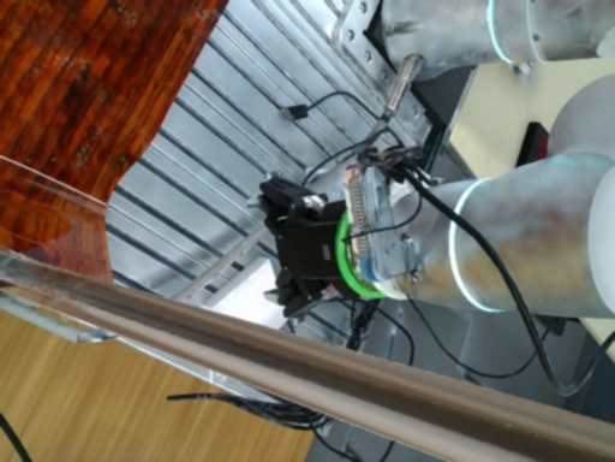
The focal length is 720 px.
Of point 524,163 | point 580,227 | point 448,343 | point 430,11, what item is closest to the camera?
point 580,227

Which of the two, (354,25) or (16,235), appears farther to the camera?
(354,25)

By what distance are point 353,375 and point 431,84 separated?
2.718 feet

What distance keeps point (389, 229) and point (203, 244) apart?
39.9 cm

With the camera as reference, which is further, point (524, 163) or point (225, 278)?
point (524, 163)

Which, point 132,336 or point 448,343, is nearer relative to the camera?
point 132,336

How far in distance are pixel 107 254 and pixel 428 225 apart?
1.094ft

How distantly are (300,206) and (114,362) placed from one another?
1.097 m

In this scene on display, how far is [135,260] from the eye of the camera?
0.788 meters

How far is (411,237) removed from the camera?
0.546 meters

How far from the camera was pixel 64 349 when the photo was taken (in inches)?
61.51

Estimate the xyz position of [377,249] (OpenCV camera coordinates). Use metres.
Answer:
(0.050, 0.013, 0.520)

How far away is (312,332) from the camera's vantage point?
3.318 feet

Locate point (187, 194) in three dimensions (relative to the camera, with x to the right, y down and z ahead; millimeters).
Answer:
(-139, -43, 841)

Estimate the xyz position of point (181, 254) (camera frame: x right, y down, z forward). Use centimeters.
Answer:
(-14.4, 2.7, 83.1)

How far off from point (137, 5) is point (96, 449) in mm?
1200

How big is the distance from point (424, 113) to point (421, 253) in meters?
0.620

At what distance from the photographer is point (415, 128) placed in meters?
1.117

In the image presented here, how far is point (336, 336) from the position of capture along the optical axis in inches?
41.19

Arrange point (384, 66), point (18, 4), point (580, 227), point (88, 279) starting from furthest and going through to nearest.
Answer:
point (384, 66)
point (18, 4)
point (88, 279)
point (580, 227)

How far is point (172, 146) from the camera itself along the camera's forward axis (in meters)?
0.803

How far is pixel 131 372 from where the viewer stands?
1.693 metres

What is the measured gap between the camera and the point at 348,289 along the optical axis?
673 millimetres
